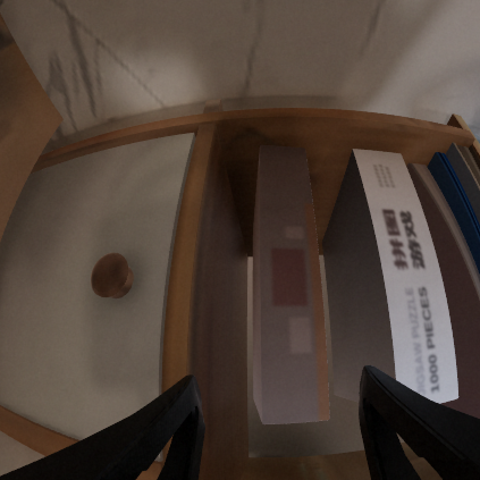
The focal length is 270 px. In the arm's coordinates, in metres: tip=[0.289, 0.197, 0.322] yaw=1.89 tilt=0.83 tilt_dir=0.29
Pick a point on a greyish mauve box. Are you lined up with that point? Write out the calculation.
Greyish mauve box: pixel (284, 351)
Going straight down, the gripper lands at: (268, 61)
Gap right in the picture ~ 0.005 m
Gap up in the picture ~ -0.056 m
Picture right, in the arm's axes = (cos(yaw), sin(yaw)) = (cos(1.89), sin(1.89)) = (-0.314, 0.949)
Picture up, in the arm's axes = (-sin(yaw), cos(yaw)) = (-0.949, -0.314)
Move = gap right * picture right + gap up * picture up = 0.005 * (-0.314, 0.949) + (-0.056) * (-0.949, -0.314) = (0.052, 0.022) m
New position = tip + move = (0.289, 0.197) + (0.052, 0.022) = (0.341, 0.219) m
Distance to move = sqrt(0.052**2 + 0.022**2) = 0.056 m
Lined up (within 0.02 m)? 0.056 >= 0.02, so no
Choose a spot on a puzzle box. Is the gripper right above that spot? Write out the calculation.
Puzzle box: pixel (390, 243)
Going straight down, the gripper lands at: (268, 61)
Gap right in the picture ~ 0.084 m
Gap up in the picture ~ -0.058 m
Picture right, in the arm's axes = (cos(yaw), sin(yaw)) = (cos(1.89), sin(1.89)) = (-0.314, 0.949)
Picture up, in the arm's axes = (-sin(yaw), cos(yaw)) = (-0.949, -0.314)
Move = gap right * picture right + gap up * picture up = 0.084 * (-0.314, 0.949) + (-0.058) * (-0.949, -0.314) = (0.029, 0.098) m
New position = tip + move = (0.289, 0.197) + (0.029, 0.098) = (0.318, 0.295) m
Distance to move = sqrt(0.029**2 + 0.098**2) = 0.102 m
Lined up (within 0.02 m)? 0.102 >= 0.02, so no
